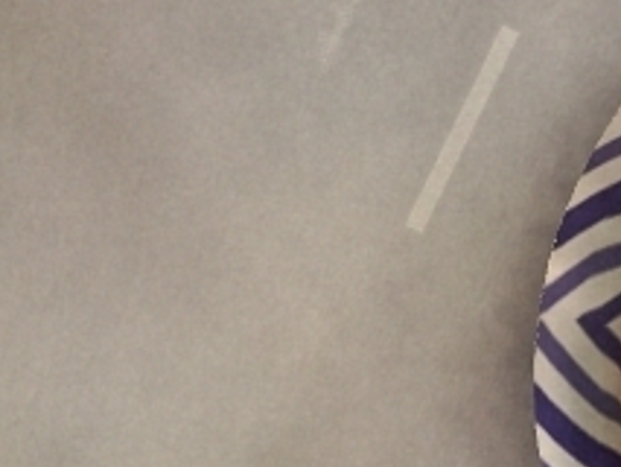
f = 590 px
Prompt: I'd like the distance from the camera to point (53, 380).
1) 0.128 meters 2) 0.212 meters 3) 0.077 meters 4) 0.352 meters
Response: 1

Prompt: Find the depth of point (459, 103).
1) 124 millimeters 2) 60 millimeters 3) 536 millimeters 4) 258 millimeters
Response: 1

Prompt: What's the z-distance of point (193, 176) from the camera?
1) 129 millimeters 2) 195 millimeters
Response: 1

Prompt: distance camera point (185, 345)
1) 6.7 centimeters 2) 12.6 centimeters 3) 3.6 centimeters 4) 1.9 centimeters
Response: 2

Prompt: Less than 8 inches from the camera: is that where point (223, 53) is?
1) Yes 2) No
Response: 1

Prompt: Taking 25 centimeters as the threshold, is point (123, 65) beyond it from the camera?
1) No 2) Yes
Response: 1

